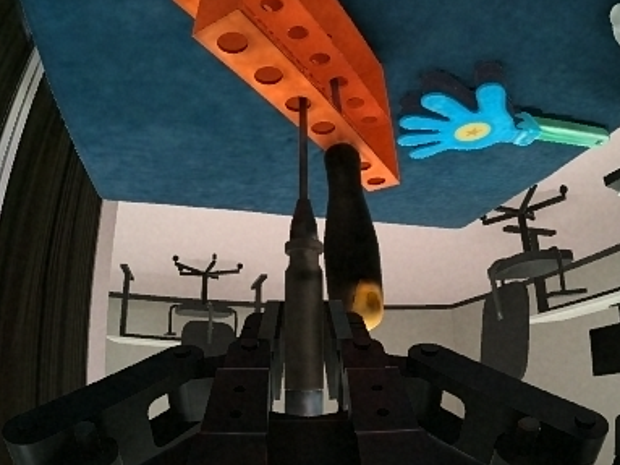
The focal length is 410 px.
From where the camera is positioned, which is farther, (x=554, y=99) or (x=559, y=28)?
(x=554, y=99)

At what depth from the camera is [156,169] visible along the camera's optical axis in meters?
0.467

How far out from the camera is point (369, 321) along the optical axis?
18.5 cm

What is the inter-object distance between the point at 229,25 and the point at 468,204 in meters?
0.535

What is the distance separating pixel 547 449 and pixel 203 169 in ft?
1.500

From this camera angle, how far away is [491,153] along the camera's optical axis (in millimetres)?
448

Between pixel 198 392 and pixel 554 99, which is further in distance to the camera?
pixel 554 99

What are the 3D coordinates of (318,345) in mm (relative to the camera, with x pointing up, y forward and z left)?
(-42, 148, -3)

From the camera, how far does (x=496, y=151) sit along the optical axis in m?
0.444

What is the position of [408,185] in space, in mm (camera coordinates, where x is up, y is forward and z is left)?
(61, 530, -131)

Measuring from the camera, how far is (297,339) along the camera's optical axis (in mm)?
147

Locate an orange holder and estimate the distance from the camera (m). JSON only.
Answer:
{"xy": [277, 49], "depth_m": 0.154}

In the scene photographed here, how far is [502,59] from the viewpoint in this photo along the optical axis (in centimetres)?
29.7

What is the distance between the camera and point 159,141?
1.343 feet

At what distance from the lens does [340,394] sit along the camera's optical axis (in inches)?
4.44

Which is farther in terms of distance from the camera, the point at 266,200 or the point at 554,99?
the point at 266,200

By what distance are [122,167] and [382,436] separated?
0.476 m

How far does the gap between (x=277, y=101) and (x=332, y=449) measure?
15.7cm
